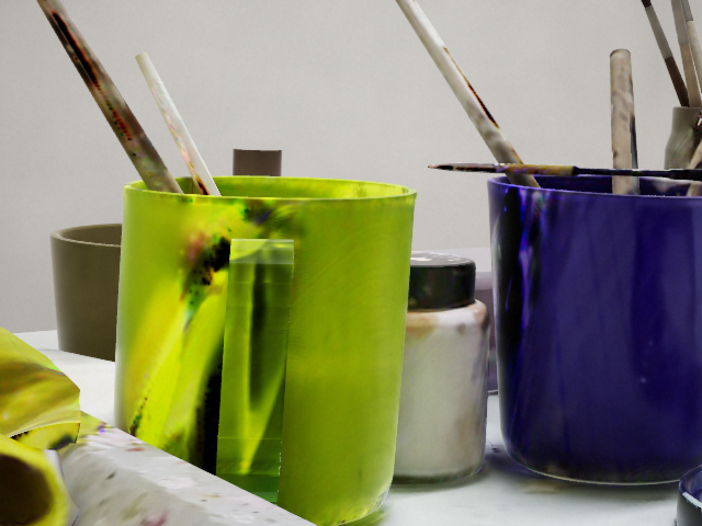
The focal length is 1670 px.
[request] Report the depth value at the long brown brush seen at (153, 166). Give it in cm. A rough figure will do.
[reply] about 47 centimeters
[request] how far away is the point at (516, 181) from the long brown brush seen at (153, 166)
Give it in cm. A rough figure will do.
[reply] about 16 centimeters
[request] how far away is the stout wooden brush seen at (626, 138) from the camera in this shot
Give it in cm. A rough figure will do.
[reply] about 60 centimeters
